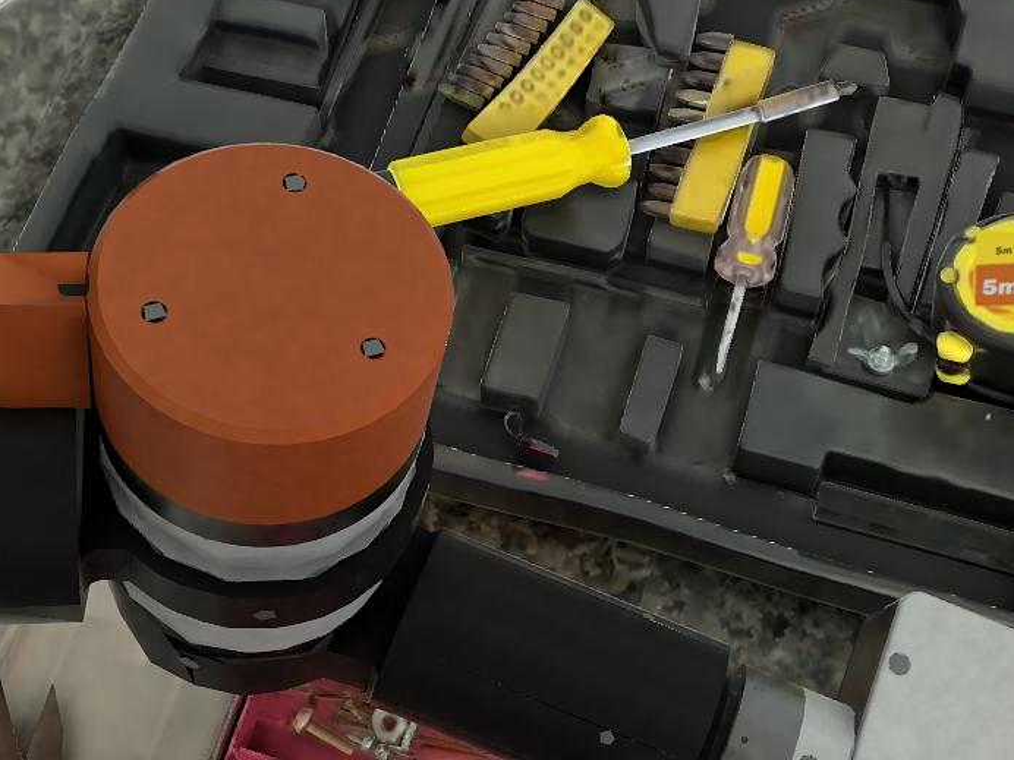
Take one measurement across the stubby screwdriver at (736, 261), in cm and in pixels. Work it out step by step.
True size ≈ 2.3 cm
Edge pixels: (715, 256), (774, 271)
Apparent size = √((774 − 715)² + (271 − 256)²) = 61 px
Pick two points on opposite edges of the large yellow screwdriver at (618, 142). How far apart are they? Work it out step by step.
True size ≈ 2.4 cm
Edge pixels: (613, 118), (626, 179)
Apparent size = √((626 − 613)² + (179 − 118)²) = 62 px
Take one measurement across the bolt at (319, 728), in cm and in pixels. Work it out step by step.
True size ≈ 2.1 cm
Edge pixels: (296, 716), (355, 746)
Apparent size = √((355 − 296)² + (746 − 716)²) = 66 px
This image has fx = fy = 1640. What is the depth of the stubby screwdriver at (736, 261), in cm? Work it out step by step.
Distance = focal length × true size / apparent size = 1640 × 2.3 / 61 = 61.8 cm
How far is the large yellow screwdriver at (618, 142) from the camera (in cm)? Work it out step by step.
Distance = focal length × true size / apparent size = 1640 × 2.4 / 62 = 63.5 cm
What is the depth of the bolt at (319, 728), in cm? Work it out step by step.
Distance = focal length × true size / apparent size = 1640 × 2.1 / 66 = 52.2 cm
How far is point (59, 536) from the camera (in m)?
0.327
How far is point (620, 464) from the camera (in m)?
0.598
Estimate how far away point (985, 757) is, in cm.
38.9
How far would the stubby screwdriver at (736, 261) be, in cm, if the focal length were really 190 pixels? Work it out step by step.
Distance = focal length × true size / apparent size = 190 × 2.3 / 61 = 7.2 cm
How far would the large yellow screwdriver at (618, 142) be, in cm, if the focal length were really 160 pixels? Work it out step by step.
Distance = focal length × true size / apparent size = 160 × 2.4 / 62 = 6.2 cm
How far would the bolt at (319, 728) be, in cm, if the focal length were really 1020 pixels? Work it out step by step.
Distance = focal length × true size / apparent size = 1020 × 2.1 / 66 = 32.5 cm
